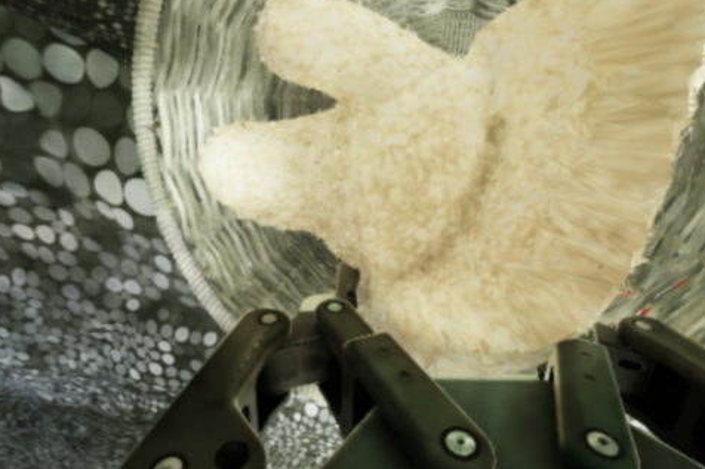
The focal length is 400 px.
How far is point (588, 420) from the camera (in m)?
0.075
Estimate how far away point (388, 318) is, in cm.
13.3
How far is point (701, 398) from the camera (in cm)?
9.7
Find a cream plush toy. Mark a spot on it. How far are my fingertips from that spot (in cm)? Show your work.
Where the fingertips would meet: pixel (423, 277), depth: about 17.0 cm
Cream plush toy: pixel (536, 215), depth: about 12.3 cm
Ahead = object depth - fingertip depth = 12.3 - 17.0 = -4.7 cm
Right of the fingertips: about 2.9 cm
Down from the fingertips: about -2.5 cm
Distance = sqrt(ahead^2 + right^2 + down^2) = sqrt((-4.7)^2 + 2.9^2 + (-2.5)^2) = 6.1 cm
